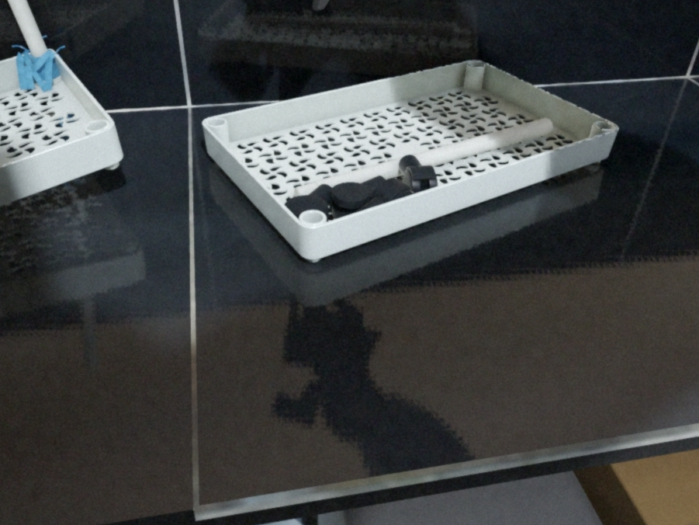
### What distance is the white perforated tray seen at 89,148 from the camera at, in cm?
46.4

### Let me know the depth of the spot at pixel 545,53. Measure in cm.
72.1

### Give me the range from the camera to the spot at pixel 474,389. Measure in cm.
37.4

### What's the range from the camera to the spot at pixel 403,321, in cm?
41.8

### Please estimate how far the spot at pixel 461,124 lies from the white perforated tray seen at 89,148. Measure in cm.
35.7

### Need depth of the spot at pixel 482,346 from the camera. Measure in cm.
40.2

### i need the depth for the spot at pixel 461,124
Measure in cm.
63.9

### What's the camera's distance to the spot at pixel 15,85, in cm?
59.3

